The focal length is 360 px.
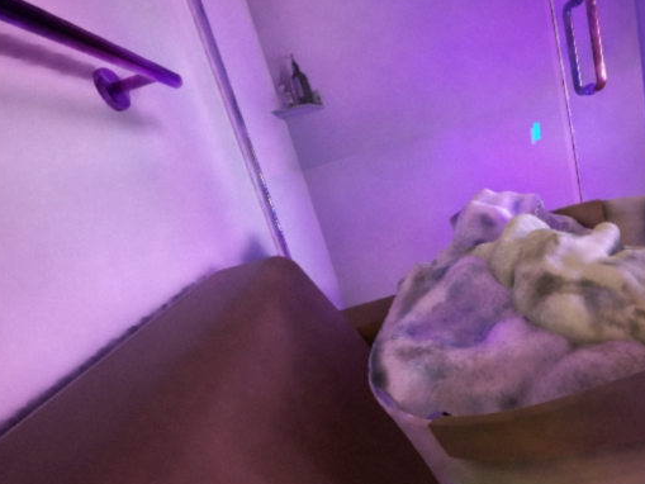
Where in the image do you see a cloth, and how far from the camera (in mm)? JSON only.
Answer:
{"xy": [630, 295], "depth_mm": 236}

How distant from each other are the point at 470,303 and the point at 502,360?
0.272ft

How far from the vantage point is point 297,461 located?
0.230m

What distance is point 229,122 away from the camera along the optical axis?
88.4 cm

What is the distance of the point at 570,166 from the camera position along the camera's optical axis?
1.552m

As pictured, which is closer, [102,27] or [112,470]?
[112,470]

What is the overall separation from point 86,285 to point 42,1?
0.301 metres

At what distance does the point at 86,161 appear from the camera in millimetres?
391

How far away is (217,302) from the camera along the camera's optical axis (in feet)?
1.210

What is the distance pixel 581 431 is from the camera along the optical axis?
0.172 meters

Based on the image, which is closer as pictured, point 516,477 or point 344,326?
point 516,477

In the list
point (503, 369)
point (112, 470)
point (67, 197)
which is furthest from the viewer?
point (67, 197)

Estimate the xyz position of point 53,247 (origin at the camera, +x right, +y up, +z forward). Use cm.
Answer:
(-22.3, -0.6, 32.3)

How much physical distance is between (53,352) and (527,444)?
0.336 m

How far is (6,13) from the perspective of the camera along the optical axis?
0.258 meters

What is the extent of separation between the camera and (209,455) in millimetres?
187

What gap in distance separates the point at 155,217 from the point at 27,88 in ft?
0.570

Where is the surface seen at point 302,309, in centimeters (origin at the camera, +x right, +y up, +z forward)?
(-2.0, -7.9, 41.4)

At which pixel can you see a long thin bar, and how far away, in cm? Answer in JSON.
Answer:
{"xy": [12, 9], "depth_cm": 25.9}
